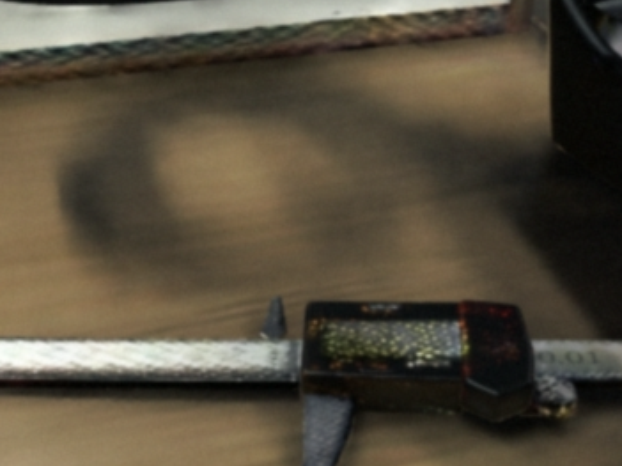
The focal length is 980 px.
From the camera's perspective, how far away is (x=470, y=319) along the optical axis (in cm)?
26.9

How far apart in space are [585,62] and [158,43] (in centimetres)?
17.5

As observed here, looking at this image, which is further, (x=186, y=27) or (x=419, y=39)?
(x=419, y=39)

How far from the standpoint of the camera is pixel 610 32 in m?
0.370

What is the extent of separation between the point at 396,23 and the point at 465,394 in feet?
0.752

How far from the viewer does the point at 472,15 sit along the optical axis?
0.446 metres

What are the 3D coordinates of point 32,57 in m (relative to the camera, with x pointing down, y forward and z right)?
(-0.070, 0.396, -0.111)

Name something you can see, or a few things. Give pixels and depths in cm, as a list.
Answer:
- digital caliper (330, 369): 25.6 cm

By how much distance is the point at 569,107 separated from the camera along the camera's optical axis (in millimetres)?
360

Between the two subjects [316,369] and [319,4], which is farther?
[319,4]

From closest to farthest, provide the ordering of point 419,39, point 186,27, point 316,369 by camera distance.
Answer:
point 316,369
point 186,27
point 419,39

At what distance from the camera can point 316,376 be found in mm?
255

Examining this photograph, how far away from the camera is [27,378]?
26.3 cm

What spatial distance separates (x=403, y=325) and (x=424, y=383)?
0.068 ft

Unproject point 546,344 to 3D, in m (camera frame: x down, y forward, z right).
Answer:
(0.032, 0.273, 0.067)

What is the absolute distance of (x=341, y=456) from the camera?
0.243 m

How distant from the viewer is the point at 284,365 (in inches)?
10.50

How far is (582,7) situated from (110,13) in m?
0.199
